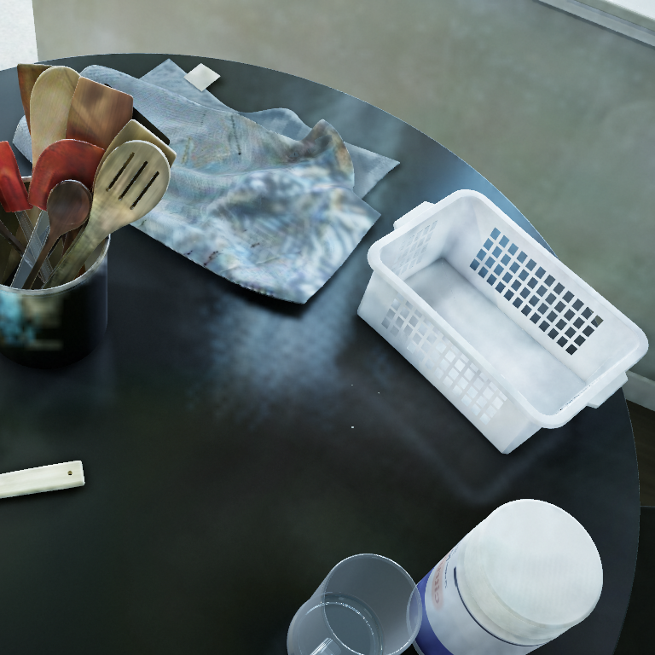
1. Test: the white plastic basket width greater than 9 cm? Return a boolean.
True
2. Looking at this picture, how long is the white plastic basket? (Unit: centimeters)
29.0 cm.
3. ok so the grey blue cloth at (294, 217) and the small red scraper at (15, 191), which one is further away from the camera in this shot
The grey blue cloth.
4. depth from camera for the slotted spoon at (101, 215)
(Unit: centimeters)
82.4 cm.
